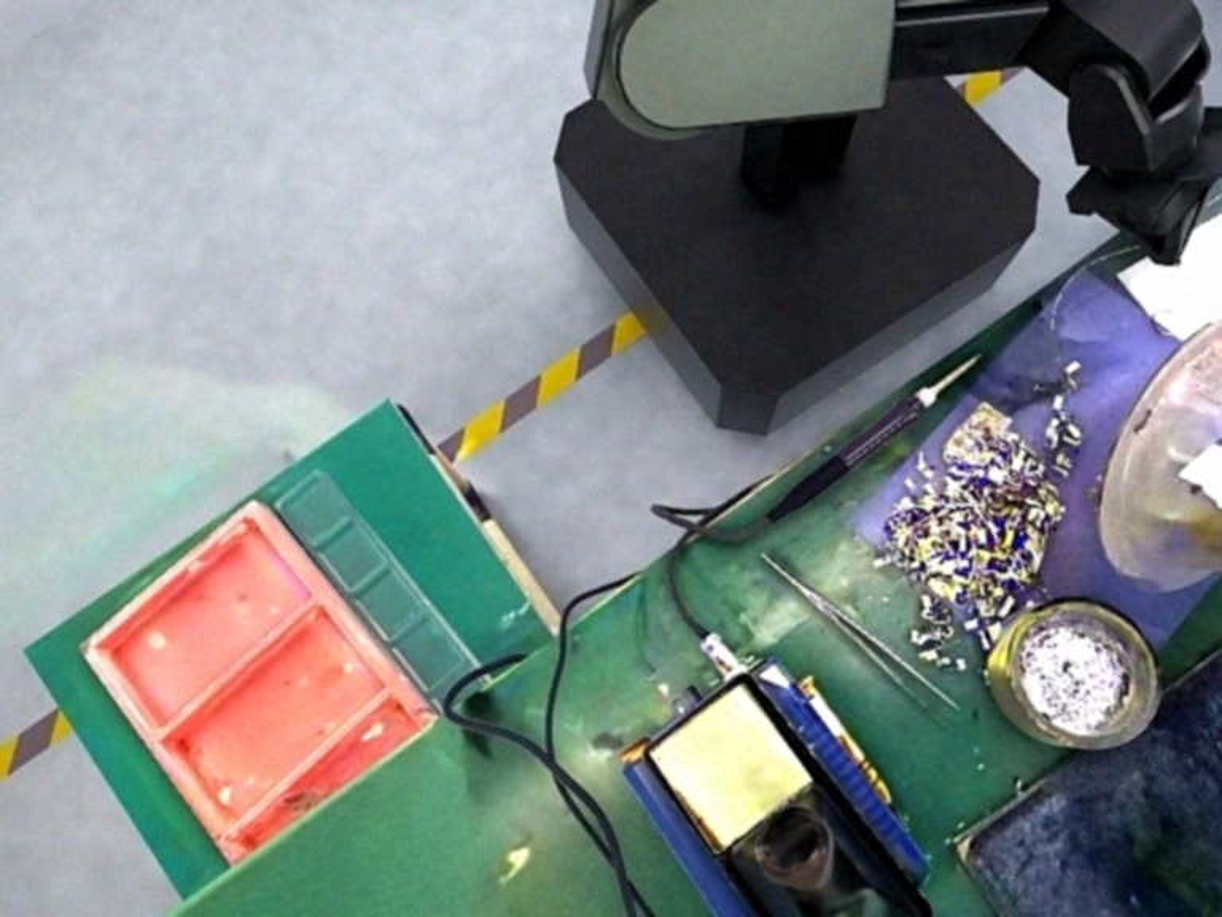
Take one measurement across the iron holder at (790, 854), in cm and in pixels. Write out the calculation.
Actual size ≈ 8.6 cm
Edge pixels: (727, 878), (841, 789)
Size in the image = √((841 - 727)² + (878 - 789)²) = 145 px
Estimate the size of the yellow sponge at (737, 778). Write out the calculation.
Actual size ≈ 7.0 cm
Edge pixels: (693, 717), (765, 817)
Size in the image = √((765 - 693)² + (817 - 717)²) = 123 px
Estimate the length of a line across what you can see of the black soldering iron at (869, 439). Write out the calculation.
Actual size ≈ 20.6 cm
Edge pixels: (764, 517), (973, 362)
Size in the image = √((973 - 764)² + (517 - 362)²) = 260 px
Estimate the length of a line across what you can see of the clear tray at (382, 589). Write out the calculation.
Actual size ≈ 7.1 cm
Edge pixels: (355, 611), (405, 570)
Size in the image = √((405 - 355)² + (611 - 570)²) = 65 px
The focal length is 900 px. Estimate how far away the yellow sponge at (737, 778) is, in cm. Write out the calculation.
Depth = focal length · actual size / size in the image = 900 · 7.0 / 123 = 51.2 cm
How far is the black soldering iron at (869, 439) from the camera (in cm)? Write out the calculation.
Depth = focal length · actual size / size in the image = 900 · 20.6 / 260 = 71.3 cm
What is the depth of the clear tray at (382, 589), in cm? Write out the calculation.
Depth = focal length · actual size / size in the image = 900 · 7.1 / 65 = 98.3 cm
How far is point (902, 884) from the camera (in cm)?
52.8
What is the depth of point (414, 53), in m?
1.858
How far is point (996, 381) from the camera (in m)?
0.716
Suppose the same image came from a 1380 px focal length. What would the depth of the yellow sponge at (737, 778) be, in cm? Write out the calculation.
Depth = focal length · actual size / size in the image = 1380 · 7.0 / 123 = 78.5 cm
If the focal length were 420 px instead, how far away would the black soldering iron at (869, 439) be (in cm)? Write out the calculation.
Depth = focal length · actual size / size in the image = 420 · 20.6 / 260 = 33.3 cm
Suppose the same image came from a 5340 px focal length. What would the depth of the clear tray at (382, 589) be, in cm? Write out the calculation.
Depth = focal length · actual size / size in the image = 5340 · 7.1 / 65 = 583.3 cm
